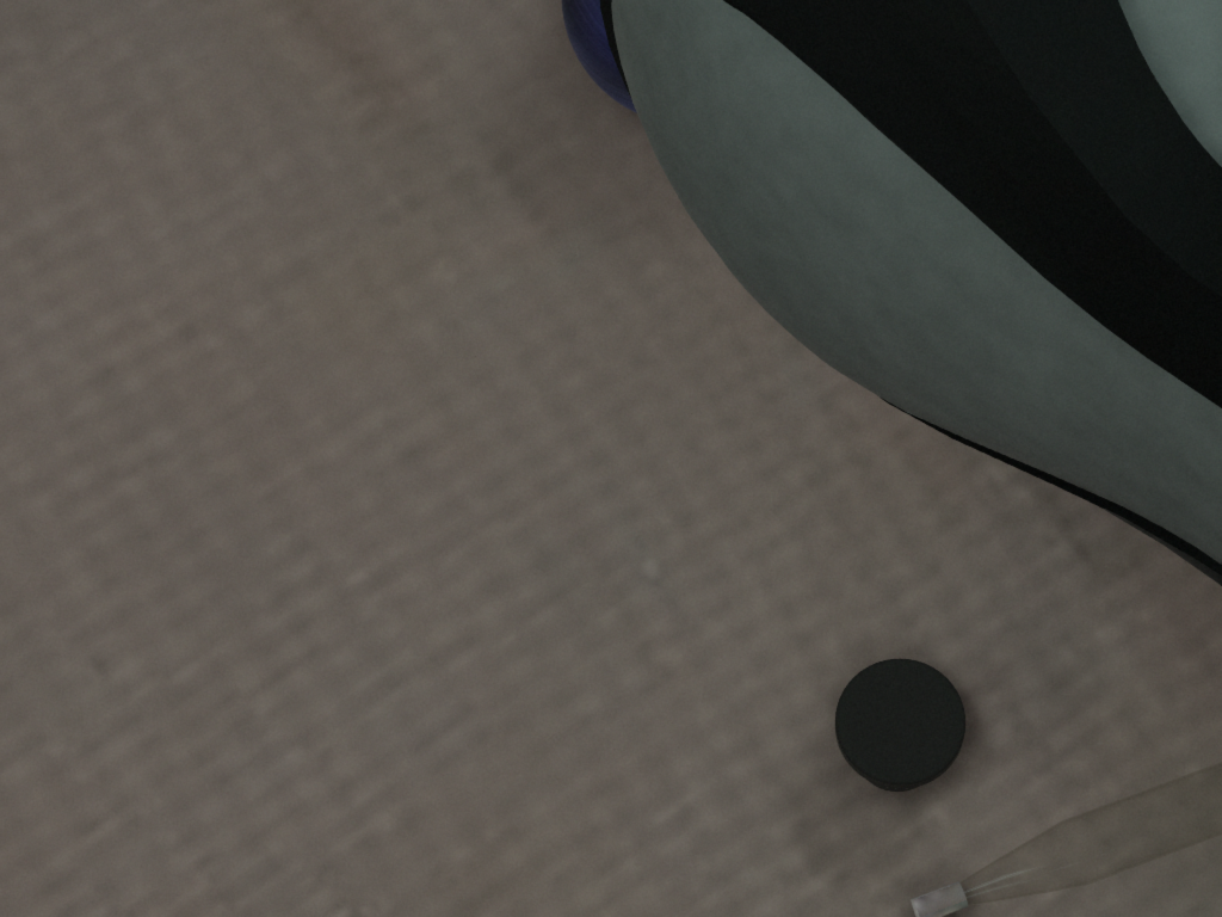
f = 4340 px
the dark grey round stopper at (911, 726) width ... 3.0 cm
